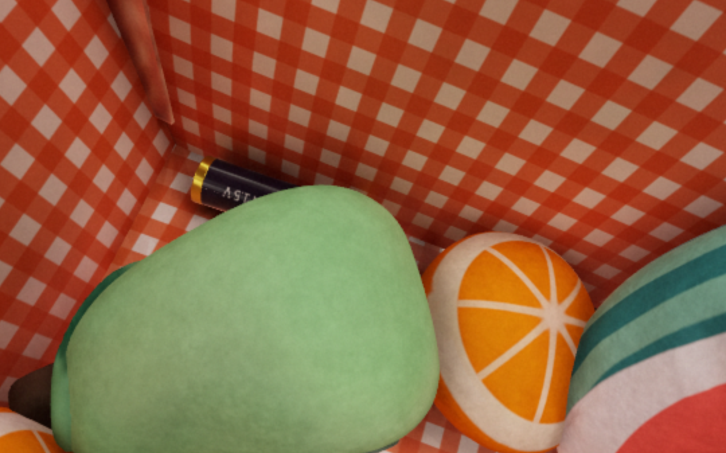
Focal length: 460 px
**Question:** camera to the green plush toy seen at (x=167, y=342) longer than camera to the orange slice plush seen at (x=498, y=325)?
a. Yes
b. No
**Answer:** b

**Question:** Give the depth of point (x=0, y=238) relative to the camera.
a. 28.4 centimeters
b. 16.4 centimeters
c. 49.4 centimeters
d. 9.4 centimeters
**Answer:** d

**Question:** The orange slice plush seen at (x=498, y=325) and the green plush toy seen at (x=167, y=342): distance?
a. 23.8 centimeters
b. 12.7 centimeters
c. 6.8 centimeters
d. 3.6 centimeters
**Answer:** c

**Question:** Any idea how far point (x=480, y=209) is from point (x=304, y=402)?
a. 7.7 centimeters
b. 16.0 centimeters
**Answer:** a

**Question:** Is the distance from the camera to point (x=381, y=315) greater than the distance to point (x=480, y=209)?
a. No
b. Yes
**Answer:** a

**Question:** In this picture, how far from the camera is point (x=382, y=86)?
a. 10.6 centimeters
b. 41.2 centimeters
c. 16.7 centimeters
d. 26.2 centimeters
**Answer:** a

